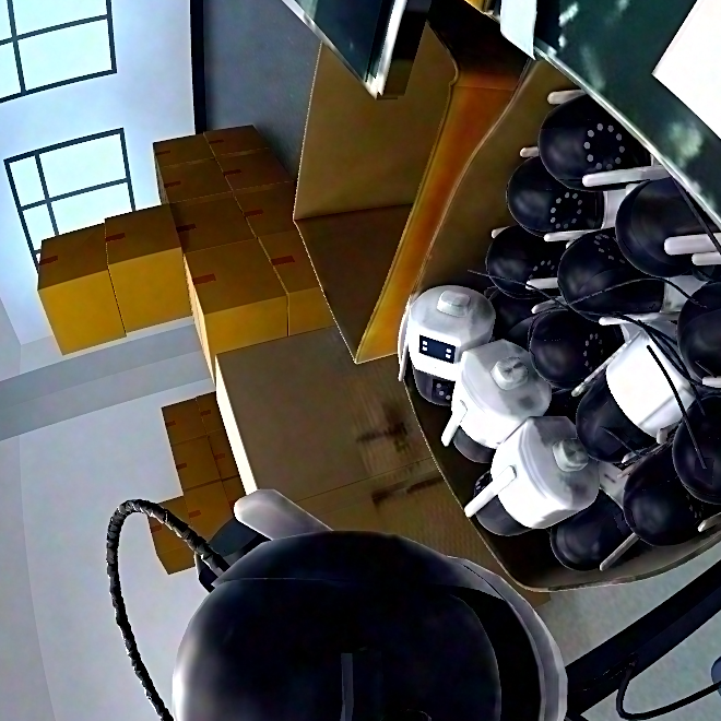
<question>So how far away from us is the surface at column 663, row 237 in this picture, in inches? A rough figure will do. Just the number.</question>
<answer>18</answer>
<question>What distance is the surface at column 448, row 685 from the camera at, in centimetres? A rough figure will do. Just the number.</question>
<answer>11</answer>
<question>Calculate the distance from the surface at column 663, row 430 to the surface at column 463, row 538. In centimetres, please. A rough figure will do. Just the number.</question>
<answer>141</answer>
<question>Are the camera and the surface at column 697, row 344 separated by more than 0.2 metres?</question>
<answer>yes</answer>
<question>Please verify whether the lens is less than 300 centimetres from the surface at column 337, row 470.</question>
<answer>yes</answer>
